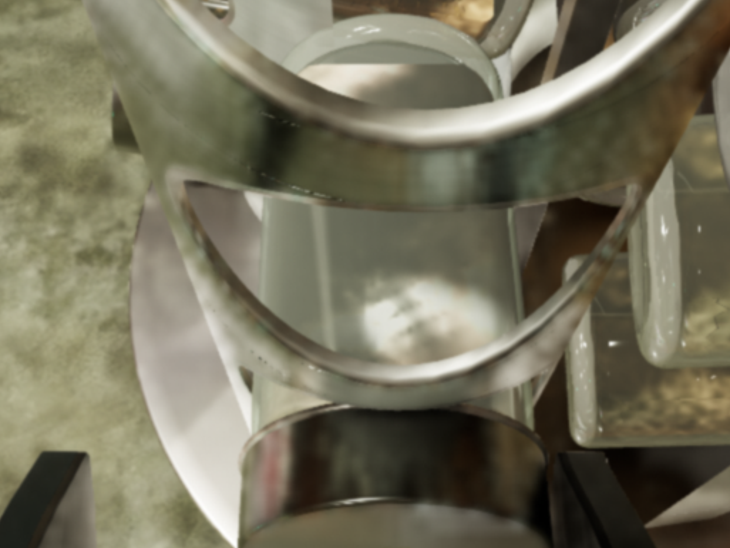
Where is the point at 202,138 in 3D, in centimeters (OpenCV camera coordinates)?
(-1.3, -1.1, 8.5)

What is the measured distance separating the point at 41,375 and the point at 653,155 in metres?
0.232

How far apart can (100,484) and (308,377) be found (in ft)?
0.550

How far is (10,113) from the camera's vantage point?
12.80 inches

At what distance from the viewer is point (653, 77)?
0.245ft

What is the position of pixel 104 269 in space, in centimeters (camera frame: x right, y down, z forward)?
(-7.4, -0.1, 30.5)

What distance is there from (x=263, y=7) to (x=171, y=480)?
0.473 ft

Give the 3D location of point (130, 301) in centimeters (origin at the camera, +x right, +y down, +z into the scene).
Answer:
(-5.9, 0.7, 27.3)

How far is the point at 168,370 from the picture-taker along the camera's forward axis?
26.5 cm

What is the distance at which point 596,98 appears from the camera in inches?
2.86

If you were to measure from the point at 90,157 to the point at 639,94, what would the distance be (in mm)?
263

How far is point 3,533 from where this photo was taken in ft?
0.428

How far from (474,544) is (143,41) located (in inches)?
3.53

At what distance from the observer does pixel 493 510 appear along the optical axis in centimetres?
13.4

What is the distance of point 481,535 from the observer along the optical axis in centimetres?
14.1

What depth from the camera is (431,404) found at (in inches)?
5.30

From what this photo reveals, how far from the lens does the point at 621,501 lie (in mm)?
140

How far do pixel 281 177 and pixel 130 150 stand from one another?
171 mm
